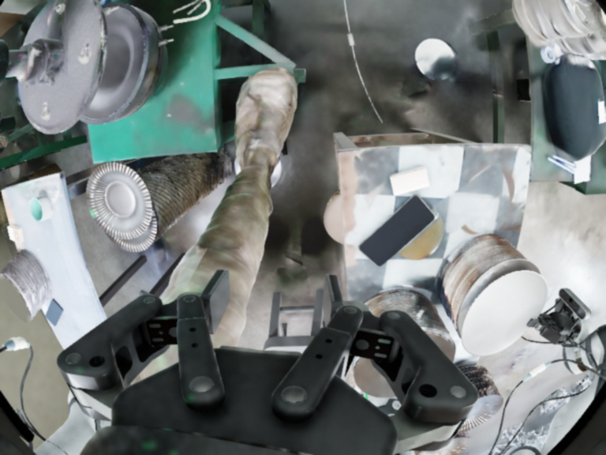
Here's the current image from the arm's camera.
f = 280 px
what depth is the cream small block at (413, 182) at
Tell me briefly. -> It's about 50.1 cm away.
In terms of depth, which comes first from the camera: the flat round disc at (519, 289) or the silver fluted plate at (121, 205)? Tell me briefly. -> The flat round disc, by the look of it.
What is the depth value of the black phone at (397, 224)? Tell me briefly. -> I'd say 54.1 cm.
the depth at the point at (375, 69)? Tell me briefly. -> It's about 108.2 cm away.
